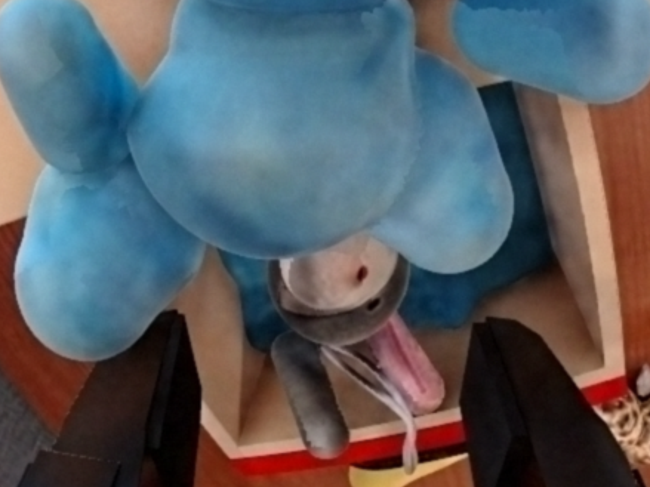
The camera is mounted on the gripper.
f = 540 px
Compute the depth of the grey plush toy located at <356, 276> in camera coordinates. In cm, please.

10 centimetres

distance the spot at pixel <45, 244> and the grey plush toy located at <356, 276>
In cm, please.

6 centimetres

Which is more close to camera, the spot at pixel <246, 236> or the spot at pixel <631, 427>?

the spot at pixel <246, 236>

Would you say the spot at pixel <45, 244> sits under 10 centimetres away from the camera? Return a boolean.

true

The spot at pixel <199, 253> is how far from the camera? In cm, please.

7 centimetres

